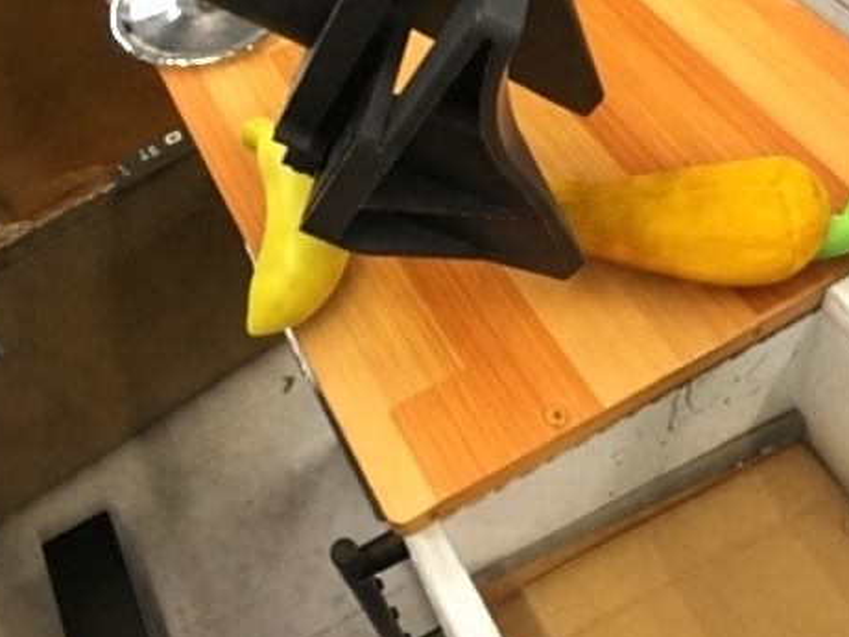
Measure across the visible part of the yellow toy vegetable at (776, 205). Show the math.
Real span ≈ 3.9 cm
Opposite edges: (772, 157), (784, 278)
Apparent span = sqrt((784 - 772)^2 + (278 - 157)^2) = 122 px
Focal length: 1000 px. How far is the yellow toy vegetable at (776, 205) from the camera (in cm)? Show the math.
Depth = focal length * real span / apparent span = 1000 * 3.9 / 122 = 32.0 cm
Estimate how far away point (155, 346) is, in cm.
89.3
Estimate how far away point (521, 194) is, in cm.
27.6
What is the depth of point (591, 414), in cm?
31.7
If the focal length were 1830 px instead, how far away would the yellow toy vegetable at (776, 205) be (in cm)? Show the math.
Depth = focal length * real span / apparent span = 1830 * 3.9 / 122 = 58.5 cm
